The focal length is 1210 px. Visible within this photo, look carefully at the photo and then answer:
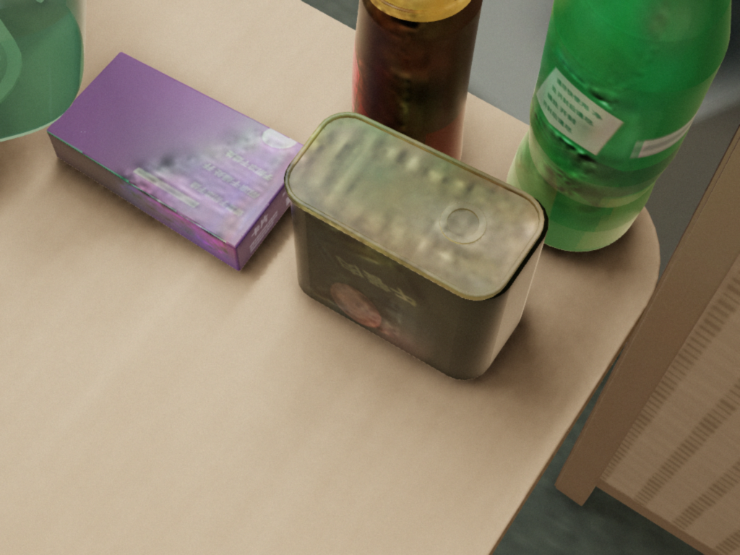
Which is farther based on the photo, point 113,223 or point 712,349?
point 712,349

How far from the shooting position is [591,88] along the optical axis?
42.5 centimetres

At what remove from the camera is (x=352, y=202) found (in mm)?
461

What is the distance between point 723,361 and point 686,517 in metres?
0.299

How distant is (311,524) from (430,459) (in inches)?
2.19

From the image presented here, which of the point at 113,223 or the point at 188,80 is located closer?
the point at 113,223

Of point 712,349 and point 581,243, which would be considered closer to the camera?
point 581,243

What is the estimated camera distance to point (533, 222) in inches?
18.02

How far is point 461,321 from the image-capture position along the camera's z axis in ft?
1.527

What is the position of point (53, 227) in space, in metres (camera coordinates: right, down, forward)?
(-0.143, -0.023, 0.549)

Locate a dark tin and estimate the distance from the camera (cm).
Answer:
(480, 239), 45.4 cm

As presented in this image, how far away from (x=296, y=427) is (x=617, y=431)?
2.012 ft

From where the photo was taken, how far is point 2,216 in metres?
0.551

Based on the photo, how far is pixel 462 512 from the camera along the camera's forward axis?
0.493 m

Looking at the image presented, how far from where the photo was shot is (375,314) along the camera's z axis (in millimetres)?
507

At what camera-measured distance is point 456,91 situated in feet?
1.646

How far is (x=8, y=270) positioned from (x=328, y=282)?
0.147 m

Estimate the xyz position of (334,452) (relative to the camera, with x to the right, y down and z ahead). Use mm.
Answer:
(-15, 73, 503)

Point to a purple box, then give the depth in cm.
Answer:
(194, 156), 53.9 cm
